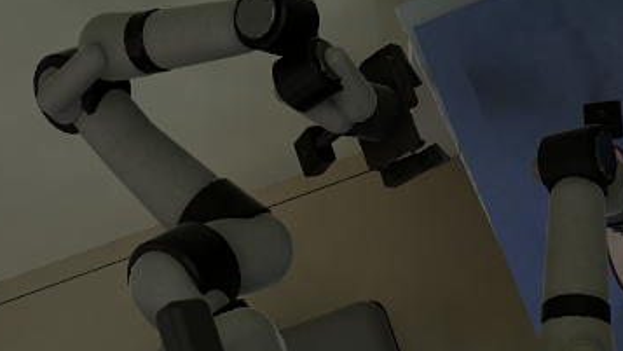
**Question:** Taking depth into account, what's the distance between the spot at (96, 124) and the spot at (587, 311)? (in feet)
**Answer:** 1.8

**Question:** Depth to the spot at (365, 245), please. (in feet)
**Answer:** 7.5

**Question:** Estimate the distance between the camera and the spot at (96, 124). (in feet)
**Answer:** 4.4

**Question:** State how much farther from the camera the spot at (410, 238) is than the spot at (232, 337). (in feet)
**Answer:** 3.7

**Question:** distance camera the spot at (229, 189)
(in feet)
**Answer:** 4.3

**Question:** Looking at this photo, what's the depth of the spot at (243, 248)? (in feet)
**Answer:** 4.1

